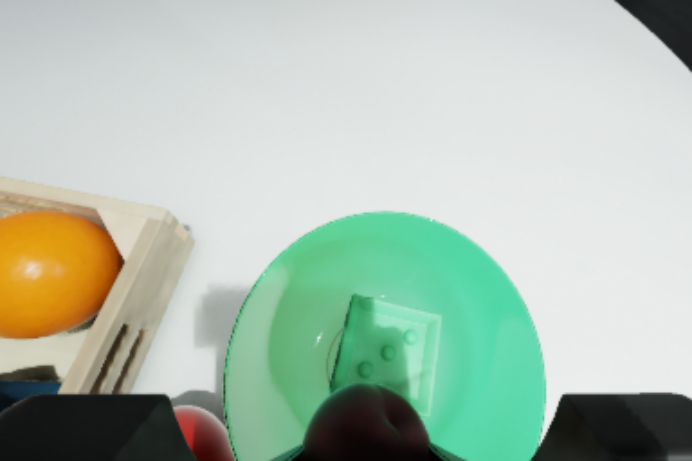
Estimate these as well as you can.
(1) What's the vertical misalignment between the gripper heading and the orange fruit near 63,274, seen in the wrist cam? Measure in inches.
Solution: up: 2.1 in
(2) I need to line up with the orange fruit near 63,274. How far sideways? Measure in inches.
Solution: left: 6.0 in
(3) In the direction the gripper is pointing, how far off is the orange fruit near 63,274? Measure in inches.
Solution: about 2.3 in
